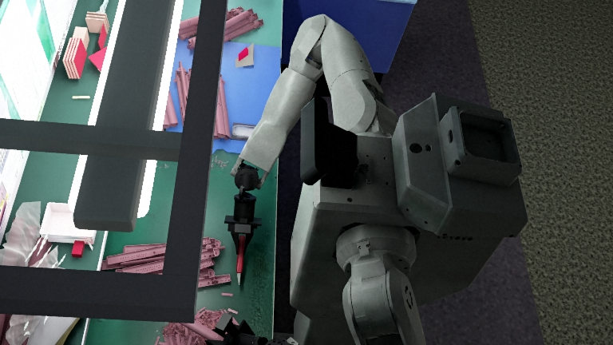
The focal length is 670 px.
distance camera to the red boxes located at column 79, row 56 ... 170 cm
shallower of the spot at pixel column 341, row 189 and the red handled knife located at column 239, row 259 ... the spot at pixel column 341, row 189
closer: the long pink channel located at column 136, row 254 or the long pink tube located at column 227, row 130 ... the long pink channel
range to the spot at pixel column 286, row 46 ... 327 cm
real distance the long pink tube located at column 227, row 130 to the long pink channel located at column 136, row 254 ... 51 cm
